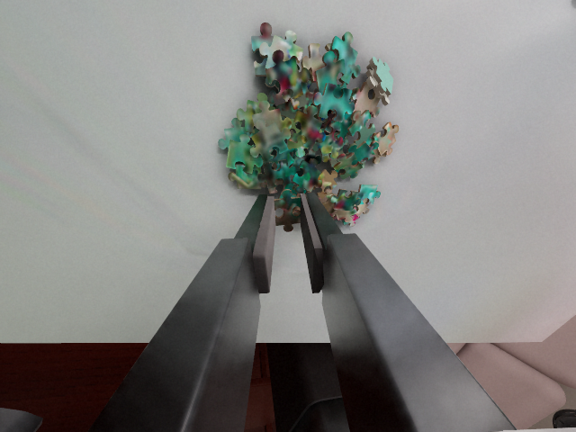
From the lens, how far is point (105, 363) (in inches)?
41.97

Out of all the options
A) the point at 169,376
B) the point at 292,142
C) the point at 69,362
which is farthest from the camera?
the point at 69,362

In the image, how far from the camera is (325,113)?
80mm

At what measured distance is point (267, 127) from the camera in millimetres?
77

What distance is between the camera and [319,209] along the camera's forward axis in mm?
62

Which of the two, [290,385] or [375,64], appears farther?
[290,385]

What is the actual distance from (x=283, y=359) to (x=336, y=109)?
43.8cm

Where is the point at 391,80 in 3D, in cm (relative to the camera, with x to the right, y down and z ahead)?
(5.3, -7.0, 8.6)

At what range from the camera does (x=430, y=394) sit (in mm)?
15

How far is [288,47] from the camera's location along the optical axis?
7.1 cm

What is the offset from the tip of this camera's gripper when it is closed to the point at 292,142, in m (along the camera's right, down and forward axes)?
(0.003, -0.034, 0.003)

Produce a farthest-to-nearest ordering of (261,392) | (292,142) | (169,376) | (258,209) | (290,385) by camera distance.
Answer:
1. (261,392)
2. (290,385)
3. (292,142)
4. (258,209)
5. (169,376)

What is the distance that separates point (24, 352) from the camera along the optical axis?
0.907m

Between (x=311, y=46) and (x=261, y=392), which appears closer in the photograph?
(x=311, y=46)

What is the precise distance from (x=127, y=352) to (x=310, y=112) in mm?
1713

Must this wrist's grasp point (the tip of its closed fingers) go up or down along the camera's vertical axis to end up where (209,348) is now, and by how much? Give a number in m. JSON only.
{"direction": "down", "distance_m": 0.018}

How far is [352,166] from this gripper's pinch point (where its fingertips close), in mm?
50

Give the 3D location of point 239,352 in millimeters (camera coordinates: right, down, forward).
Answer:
(-8, 23, 28)

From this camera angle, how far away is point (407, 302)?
23 mm

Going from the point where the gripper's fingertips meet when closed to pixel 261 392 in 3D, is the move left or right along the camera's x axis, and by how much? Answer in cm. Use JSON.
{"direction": "left", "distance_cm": 12.2}

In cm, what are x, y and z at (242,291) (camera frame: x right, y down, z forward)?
(-0.8, 1.4, 3.1)

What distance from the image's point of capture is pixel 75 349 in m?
0.974

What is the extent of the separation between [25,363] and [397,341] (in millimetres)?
1920

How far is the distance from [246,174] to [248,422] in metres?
1.338

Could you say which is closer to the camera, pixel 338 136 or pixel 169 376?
pixel 169 376

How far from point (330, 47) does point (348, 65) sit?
0.035 ft

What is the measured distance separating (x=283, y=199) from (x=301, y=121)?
38mm
